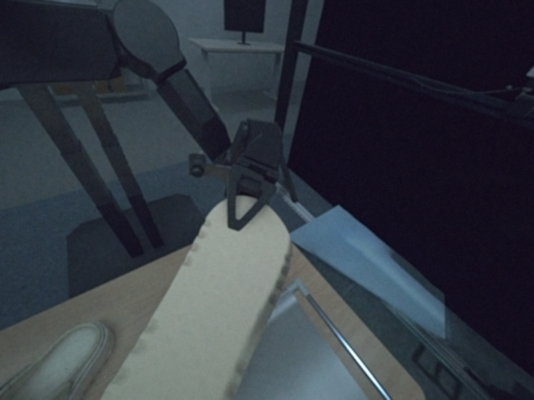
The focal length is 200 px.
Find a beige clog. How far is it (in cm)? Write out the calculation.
Pixel: (226, 291)
Edges: (166, 292), (257, 345)
Apparent size = √((257 − 166)² + (345 − 292)²) = 105 px
Real size ≈ 9.4 cm
Depth = focal length × real size / apparent size = 200 × 9.4 / 105 = 17.9 cm
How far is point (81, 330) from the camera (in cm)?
39.6
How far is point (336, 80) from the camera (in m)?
1.28
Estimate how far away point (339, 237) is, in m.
1.40
